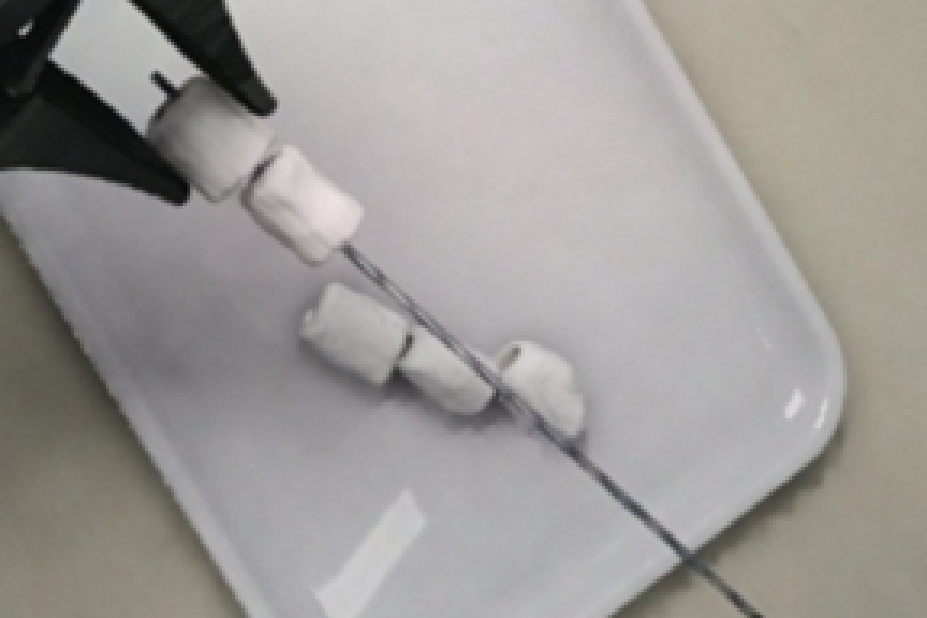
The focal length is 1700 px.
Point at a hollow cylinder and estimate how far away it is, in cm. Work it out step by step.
Location: (214, 165)
Endpoints: (174, 99), (250, 176)
Size in pixels = √((250 - 174)² + (176 - 99)²) = 108 px
Real size ≈ 2.4 cm
Distance from the camera = focal length · real size / size in pixels = 1700 · 2.4 / 108 = 37.8 cm
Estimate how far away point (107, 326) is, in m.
0.445
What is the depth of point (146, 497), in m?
0.453
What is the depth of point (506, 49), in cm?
49.3
